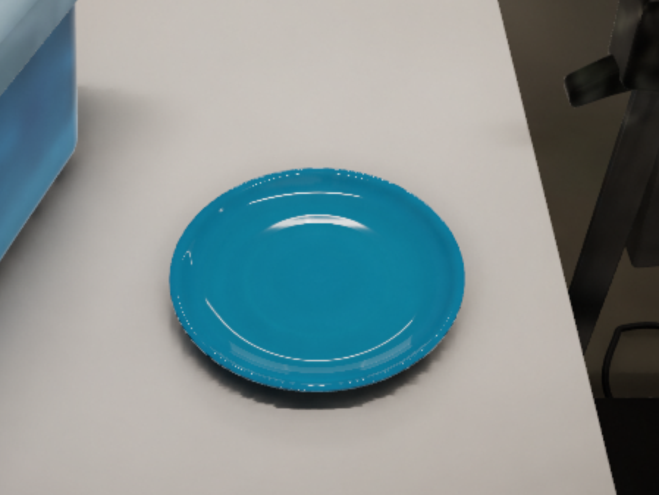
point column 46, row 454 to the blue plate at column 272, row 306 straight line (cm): 8
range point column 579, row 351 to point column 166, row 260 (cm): 15
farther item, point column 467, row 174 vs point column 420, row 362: point column 467, row 174
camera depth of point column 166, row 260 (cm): 31
